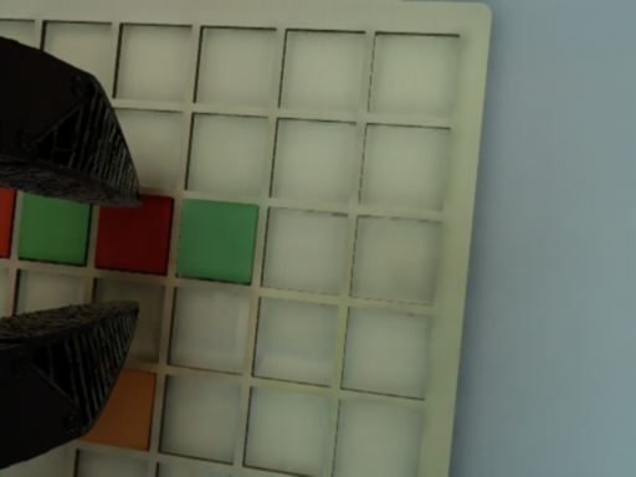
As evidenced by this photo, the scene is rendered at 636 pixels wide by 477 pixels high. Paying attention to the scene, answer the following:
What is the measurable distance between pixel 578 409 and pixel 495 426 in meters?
0.03

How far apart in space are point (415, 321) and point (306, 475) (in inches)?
2.38

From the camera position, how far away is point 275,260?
20.9cm

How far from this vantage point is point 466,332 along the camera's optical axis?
20.0cm

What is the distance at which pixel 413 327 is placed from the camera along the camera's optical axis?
0.656 feet

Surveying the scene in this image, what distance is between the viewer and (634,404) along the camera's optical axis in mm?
190

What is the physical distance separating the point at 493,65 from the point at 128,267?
13.5cm

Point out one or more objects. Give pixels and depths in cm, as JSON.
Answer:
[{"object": "green tile", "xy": [229, 240], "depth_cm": 20.8}, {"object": "red tile", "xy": [150, 244], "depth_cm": 21.3}]

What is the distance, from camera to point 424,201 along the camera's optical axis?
201mm

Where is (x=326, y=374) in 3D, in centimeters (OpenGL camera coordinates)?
(0.3, -4.3, -20.5)

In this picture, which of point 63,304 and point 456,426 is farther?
point 63,304

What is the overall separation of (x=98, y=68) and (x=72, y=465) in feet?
0.44

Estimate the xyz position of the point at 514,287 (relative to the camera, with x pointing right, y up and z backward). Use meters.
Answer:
(0.061, -0.015, -0.198)

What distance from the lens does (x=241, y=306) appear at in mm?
210

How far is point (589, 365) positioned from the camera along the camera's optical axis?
193 millimetres

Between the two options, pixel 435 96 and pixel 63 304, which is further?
pixel 63 304

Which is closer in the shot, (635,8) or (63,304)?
(635,8)

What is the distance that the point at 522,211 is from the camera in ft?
0.65
